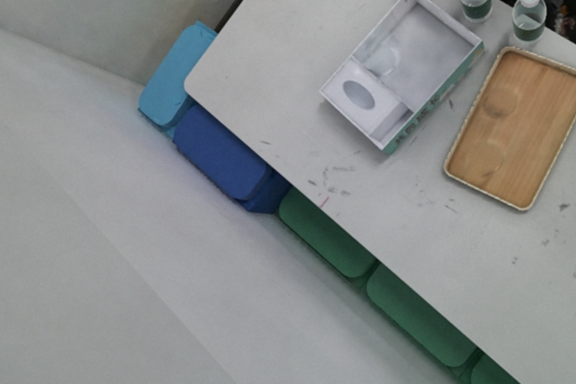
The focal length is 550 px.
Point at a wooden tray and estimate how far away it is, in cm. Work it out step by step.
Pixel: (526, 148)
Endpoints: (483, 192), (550, 59)
Apparent size = √((550 - 483)² + (192 - 59)²) = 149 px
True size ≈ 30.1 cm
Distance from the camera = focal length · true size / apparent size = 550 · 30.1 / 149 = 111.1 cm
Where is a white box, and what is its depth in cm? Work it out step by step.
Pixel: (394, 107)
Endpoints: (354, 124), (450, 16)
Apparent size = √((450 - 354)² + (124 - 16)²) = 144 px
True size ≈ 30.4 cm
Distance from the camera = focal length · true size / apparent size = 550 · 30.4 / 144 = 116.1 cm
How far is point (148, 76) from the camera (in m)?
1.869
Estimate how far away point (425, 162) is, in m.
1.166
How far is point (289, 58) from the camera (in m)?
1.318
